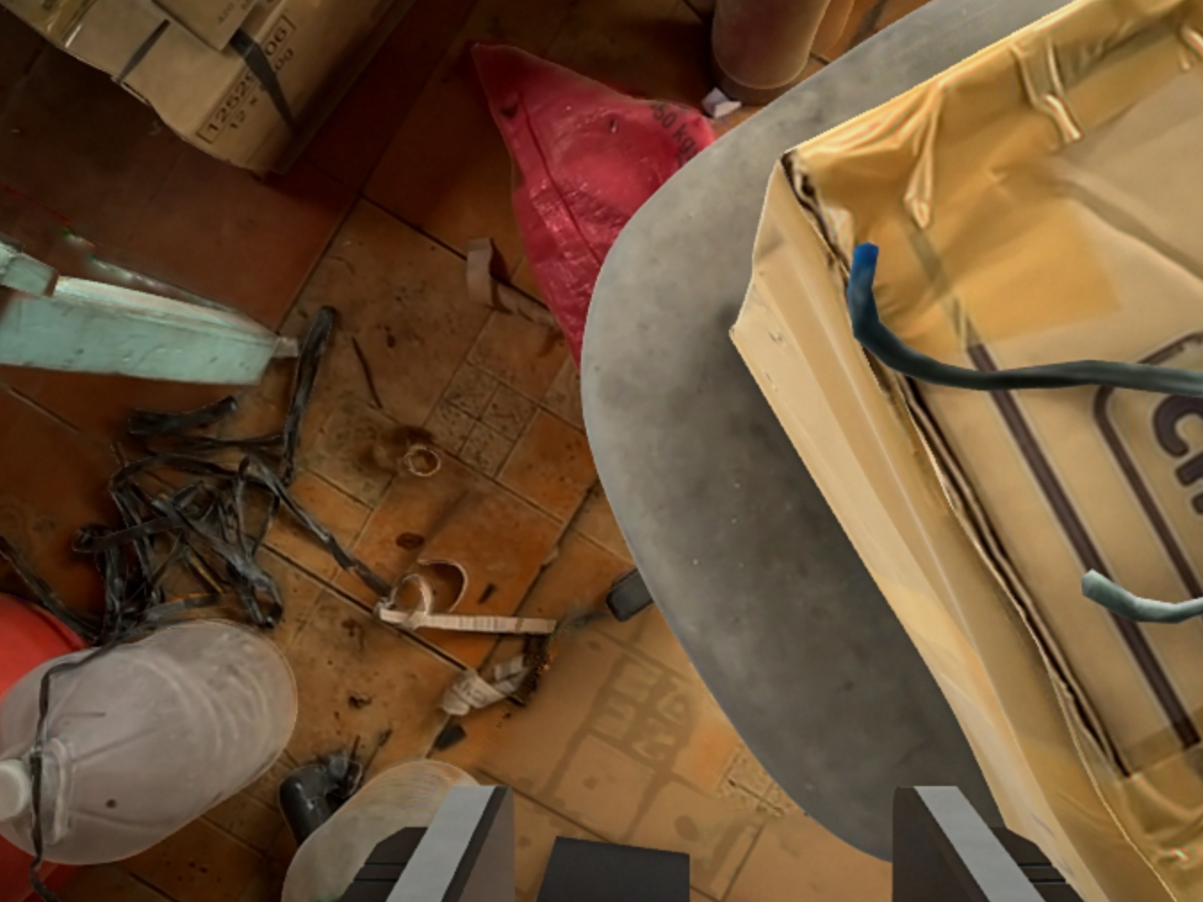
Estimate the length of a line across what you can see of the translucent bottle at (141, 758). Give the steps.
Real size ≈ 18.0 cm
Edges: (49, 659), (195, 817)
Size in pixels = √((195 − 49)² + (817 − 659)²) = 215 px
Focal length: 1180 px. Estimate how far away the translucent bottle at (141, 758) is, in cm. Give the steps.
Distance = focal length × real size ÷ size in pixels = 1180 × 18.0 ÷ 215 = 98.8 cm
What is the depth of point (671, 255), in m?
0.58
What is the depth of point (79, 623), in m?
1.22
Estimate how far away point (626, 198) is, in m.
1.03
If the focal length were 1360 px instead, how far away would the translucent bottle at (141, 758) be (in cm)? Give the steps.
Distance = focal length × real size ÷ size in pixels = 1360 × 18.0 ÷ 215 = 113.9 cm
